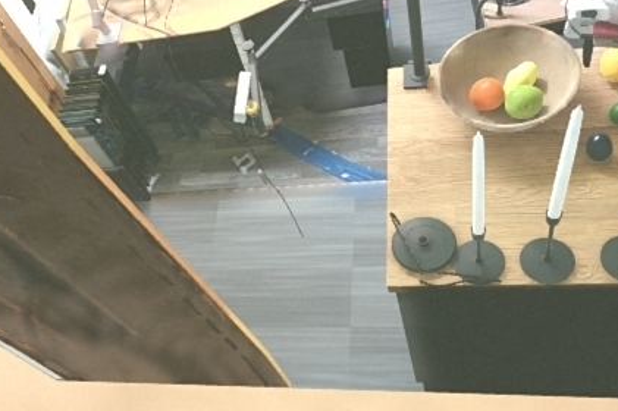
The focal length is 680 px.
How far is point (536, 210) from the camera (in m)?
1.55
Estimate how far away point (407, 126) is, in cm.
176.2
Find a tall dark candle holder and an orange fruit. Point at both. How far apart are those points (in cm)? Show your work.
Tall dark candle holder: pixel (540, 262), depth ≈ 147.6 cm
Orange fruit: pixel (483, 90), depth ≈ 164.5 cm
Gap in the image plane ≈ 40.6 cm
Depth gap = 164.5 - 147.6 = 16.9 cm
Total distance = √(gap in the image plane² + depth gap²) = √(40.6² + 16.9²) = 44.0 cm
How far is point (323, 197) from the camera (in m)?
2.71
